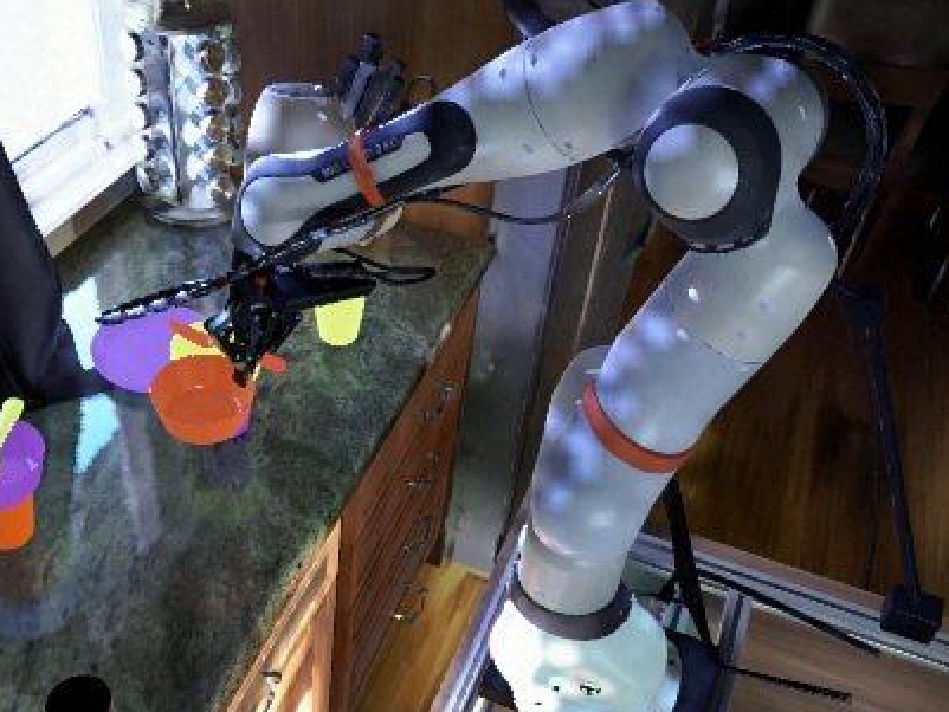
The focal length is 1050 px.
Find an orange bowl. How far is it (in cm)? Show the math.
Pixel: (195, 417)
Edges: (151, 399), (253, 399)
Apparent size = 253 - 151 = 102 px
Real size: about 11.7 cm
Depth = focal length * real size / apparent size = 1050 * 11.7 / 102 = 120.4 cm
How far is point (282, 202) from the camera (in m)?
0.952
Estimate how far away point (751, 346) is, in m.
0.849
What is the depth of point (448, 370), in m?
1.818
